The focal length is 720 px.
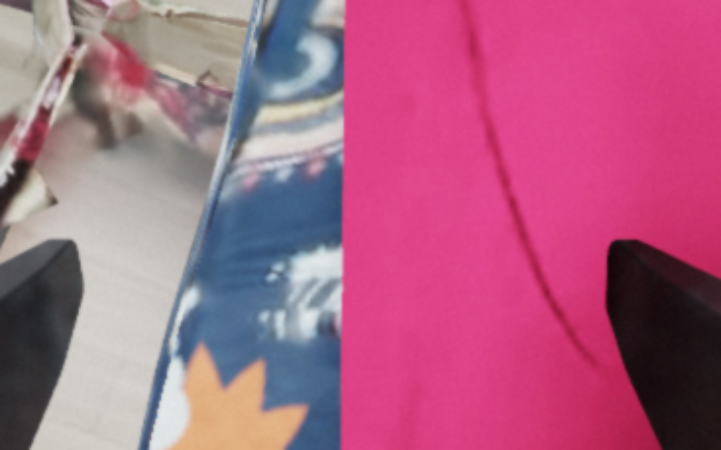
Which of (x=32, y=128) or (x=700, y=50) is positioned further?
(x=32, y=128)

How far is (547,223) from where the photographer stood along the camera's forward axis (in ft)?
0.379

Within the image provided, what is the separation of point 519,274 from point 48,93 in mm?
492

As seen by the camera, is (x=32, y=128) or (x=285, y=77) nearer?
(x=285, y=77)

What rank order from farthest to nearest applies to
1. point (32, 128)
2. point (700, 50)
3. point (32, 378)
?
point (32, 128) > point (700, 50) > point (32, 378)

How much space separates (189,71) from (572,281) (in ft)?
2.178

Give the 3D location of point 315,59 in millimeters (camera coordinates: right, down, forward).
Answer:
(-7, -26, 114)

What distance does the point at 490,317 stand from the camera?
11.5cm

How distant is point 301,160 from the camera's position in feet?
0.377

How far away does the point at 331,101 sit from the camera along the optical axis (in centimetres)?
11.5

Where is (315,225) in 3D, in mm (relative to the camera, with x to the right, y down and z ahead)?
(-7, 0, 116)

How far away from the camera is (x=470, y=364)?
11.5 centimetres

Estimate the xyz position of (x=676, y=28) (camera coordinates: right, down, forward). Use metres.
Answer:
(0.051, -0.032, 0.118)

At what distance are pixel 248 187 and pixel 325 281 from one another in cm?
2.0

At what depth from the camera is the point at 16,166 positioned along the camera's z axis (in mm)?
533

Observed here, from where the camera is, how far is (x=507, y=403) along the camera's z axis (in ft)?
0.383

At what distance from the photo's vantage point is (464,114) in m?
0.110

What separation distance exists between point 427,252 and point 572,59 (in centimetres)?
3.8

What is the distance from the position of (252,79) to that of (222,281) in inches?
1.28

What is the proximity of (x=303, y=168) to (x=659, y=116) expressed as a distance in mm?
58

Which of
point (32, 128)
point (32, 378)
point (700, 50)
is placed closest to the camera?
point (32, 378)

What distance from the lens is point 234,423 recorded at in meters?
0.117
